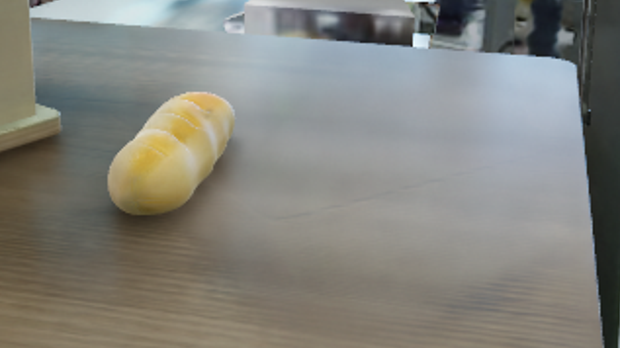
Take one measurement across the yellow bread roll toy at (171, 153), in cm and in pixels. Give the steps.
Physical size ≈ 3.1 cm
Edges: (142, 127), (201, 180)
Size in pixels = √((201 − 142)² + (180 − 127)²) = 79 px
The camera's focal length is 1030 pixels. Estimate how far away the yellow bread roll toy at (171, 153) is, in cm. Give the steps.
Distance = focal length × physical size / size in pixels = 1030 × 3.1 / 79 = 40.4 cm
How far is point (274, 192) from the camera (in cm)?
40.4
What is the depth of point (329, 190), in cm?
40.8
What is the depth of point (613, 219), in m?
0.557
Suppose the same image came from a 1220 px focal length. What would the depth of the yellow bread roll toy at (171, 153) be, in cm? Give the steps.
Distance = focal length × physical size / size in pixels = 1220 × 3.1 / 79 = 47.9 cm
